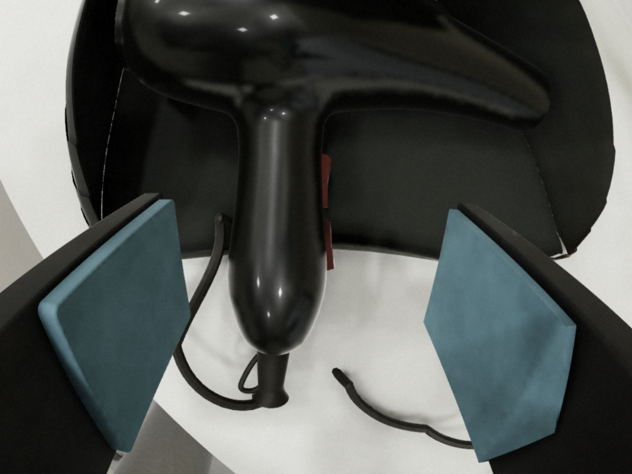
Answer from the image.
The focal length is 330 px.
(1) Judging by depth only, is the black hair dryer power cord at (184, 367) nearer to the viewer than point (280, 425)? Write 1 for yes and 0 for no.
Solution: 1
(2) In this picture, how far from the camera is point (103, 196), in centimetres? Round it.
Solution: 16cm
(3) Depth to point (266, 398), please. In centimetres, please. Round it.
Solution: 14cm
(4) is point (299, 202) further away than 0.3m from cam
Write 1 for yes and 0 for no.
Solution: 0
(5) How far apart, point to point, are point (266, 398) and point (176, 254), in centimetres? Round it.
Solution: 11cm
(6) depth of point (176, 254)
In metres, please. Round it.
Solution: 0.06m
